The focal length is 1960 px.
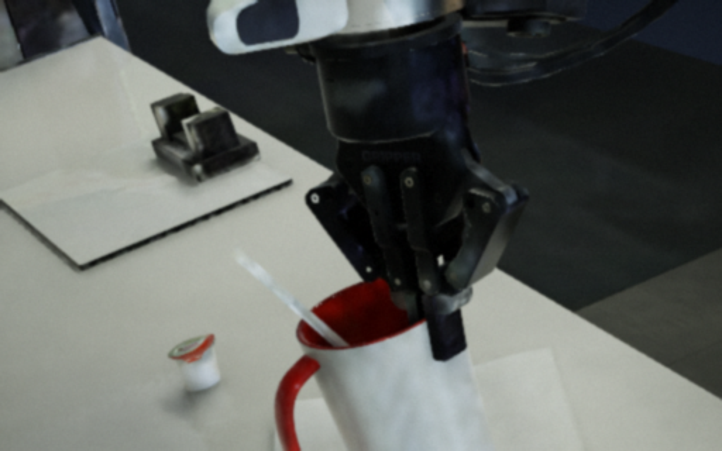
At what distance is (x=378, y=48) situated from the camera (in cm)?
94.7

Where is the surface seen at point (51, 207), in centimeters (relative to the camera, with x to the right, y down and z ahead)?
(-28.4, -1.6, 179.2)

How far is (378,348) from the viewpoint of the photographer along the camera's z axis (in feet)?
3.319

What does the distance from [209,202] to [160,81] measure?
48.6cm

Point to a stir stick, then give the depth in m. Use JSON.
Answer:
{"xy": [334, 343], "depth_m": 1.073}

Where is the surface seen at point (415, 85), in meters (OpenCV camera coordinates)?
(0.027, -0.069, 0.955)

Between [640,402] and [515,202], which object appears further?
[640,402]

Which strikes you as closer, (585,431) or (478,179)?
(478,179)

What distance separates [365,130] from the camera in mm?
965

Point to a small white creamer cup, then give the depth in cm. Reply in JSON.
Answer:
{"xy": [198, 368], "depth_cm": 132.0}

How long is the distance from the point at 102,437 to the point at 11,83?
1089mm

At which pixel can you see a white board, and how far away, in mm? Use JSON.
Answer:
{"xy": [138, 206], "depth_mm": 1725}

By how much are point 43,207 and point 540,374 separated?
2.392 ft

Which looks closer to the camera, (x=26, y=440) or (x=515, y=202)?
(x=515, y=202)

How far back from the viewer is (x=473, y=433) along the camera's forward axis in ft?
3.456

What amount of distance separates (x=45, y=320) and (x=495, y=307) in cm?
40.2

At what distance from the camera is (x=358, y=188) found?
101.5 centimetres

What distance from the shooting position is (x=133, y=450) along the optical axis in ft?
4.164

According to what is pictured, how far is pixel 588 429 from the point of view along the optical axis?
3.699 feet

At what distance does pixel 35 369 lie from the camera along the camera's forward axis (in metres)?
1.446
